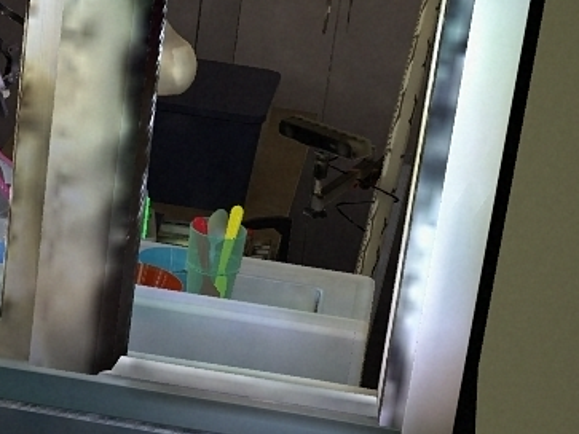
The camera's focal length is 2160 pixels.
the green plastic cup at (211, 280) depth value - 3.25 m.
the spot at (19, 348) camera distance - 2.65 m.
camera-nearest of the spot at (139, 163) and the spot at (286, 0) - The spot at (139, 163).
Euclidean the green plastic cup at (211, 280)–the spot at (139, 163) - 0.70 m.
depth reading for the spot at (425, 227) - 2.52 m.
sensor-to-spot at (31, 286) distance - 2.62 m.
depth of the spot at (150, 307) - 2.87 m.
